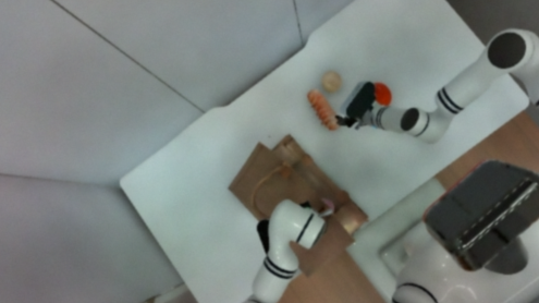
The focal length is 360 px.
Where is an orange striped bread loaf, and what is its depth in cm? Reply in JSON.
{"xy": [330, 121], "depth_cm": 110.7}
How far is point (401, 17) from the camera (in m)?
1.168
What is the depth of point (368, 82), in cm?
83.5
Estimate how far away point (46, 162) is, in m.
0.876
